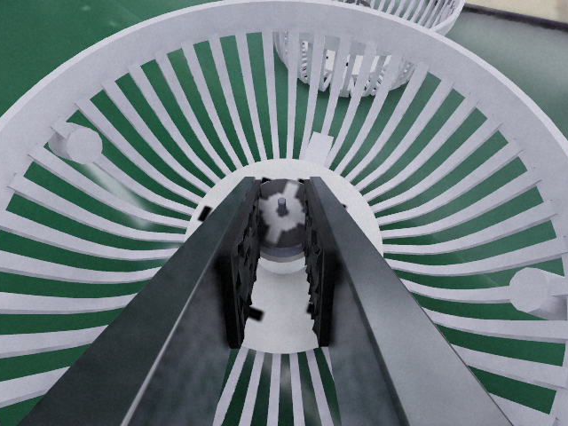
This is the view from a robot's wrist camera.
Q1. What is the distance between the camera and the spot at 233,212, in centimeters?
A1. 5.6

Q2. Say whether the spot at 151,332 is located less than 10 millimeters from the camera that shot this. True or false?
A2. false

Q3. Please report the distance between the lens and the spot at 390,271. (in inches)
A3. 1.4

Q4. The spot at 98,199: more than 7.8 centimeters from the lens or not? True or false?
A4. true

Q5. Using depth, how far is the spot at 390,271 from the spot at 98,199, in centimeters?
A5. 11.2

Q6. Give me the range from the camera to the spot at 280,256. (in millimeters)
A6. 82

